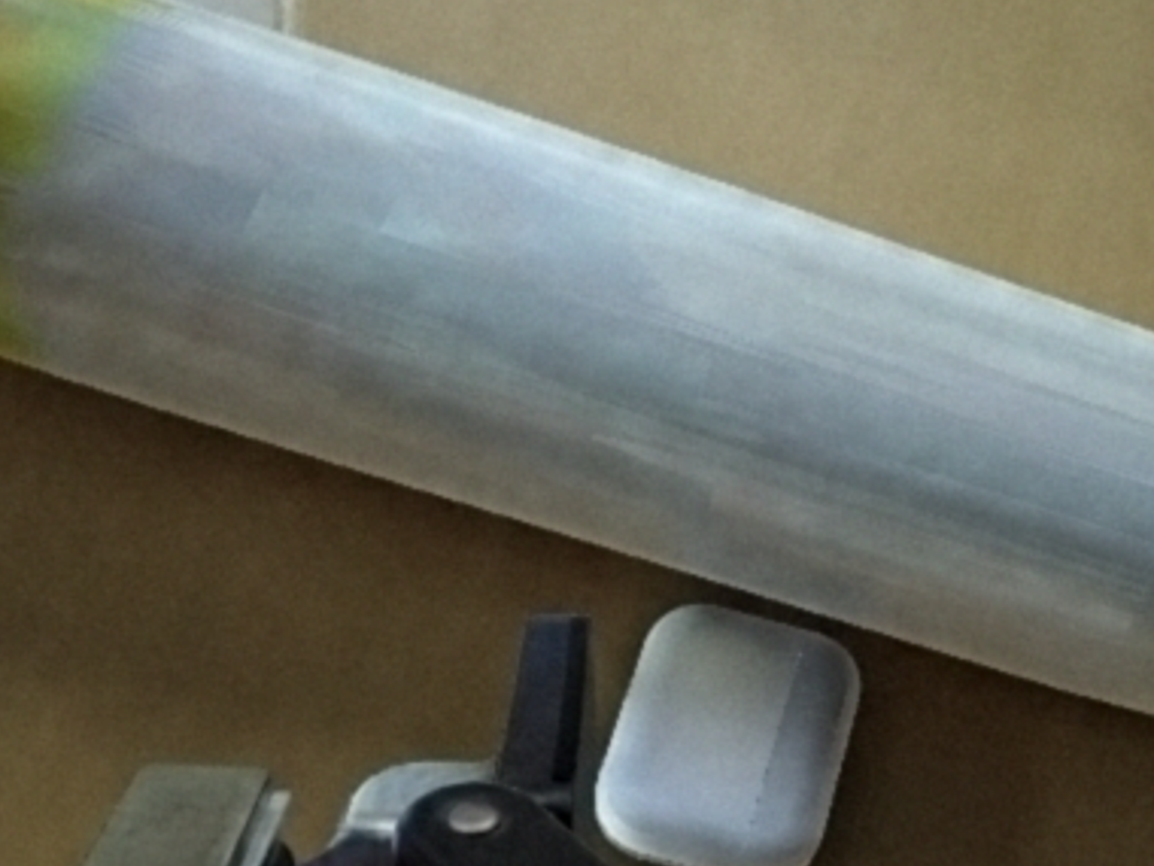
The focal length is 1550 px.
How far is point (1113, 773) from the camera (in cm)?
32.1
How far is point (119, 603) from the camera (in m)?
0.310
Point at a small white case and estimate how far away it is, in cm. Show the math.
Pixel: (690, 779)
Endpoints: (619, 716), (837, 775)
Size in the image = sqrt((837 - 619)^2 + (775 - 716)^2) = 226 px
Physical size: about 4.3 cm
Distance from the camera = focal length * physical size / size in the image = 1550 * 4.3 / 226 = 29.5 cm
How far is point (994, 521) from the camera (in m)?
0.276
